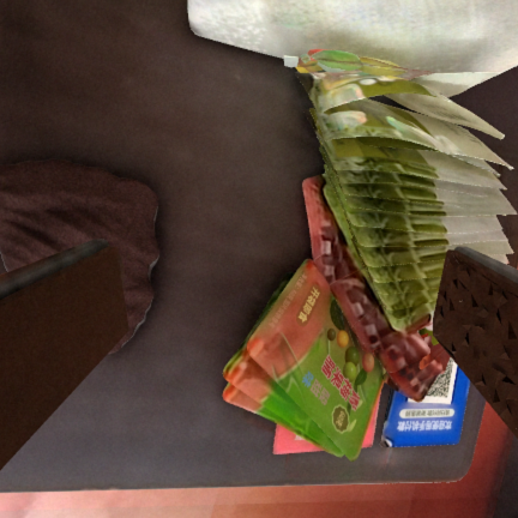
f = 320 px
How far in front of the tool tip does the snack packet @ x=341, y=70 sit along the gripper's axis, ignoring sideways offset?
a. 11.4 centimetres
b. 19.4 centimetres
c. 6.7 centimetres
b
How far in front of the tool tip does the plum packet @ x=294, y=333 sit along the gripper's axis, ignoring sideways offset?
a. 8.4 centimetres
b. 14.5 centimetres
b
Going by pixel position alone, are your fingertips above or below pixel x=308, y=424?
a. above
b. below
a
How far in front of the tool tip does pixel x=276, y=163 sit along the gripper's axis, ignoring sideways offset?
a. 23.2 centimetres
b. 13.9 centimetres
a
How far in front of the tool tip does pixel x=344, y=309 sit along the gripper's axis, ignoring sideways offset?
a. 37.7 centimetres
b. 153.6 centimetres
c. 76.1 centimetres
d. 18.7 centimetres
d
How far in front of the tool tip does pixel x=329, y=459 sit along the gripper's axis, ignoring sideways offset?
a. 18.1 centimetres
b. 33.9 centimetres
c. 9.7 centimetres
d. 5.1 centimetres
a
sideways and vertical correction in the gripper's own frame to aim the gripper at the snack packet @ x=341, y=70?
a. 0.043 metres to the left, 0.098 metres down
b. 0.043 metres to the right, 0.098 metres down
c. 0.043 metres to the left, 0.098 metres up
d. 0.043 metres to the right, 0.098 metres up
d
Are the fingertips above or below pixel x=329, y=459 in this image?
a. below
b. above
b
